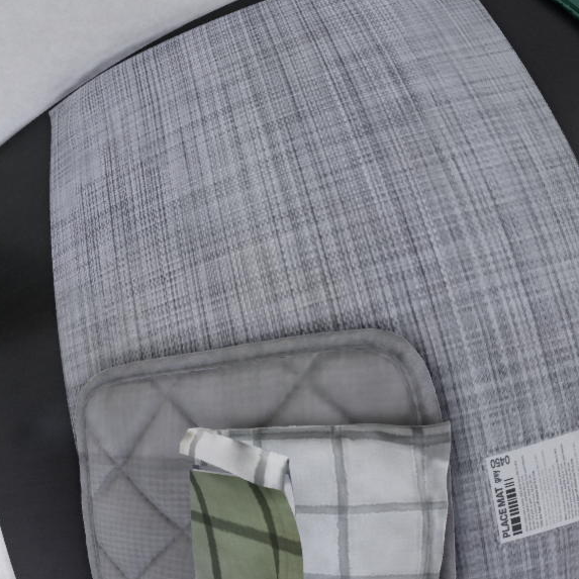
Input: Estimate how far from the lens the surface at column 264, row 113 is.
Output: about 0.255 meters
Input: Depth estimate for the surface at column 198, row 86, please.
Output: about 0.276 meters
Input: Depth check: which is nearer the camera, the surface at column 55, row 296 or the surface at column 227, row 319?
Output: the surface at column 227, row 319
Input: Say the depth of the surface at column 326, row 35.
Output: about 0.257 meters
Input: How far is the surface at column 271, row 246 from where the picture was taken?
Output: about 0.234 meters
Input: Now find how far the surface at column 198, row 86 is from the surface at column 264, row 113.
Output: about 0.059 meters
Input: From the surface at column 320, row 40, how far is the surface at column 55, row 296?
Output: about 0.244 meters
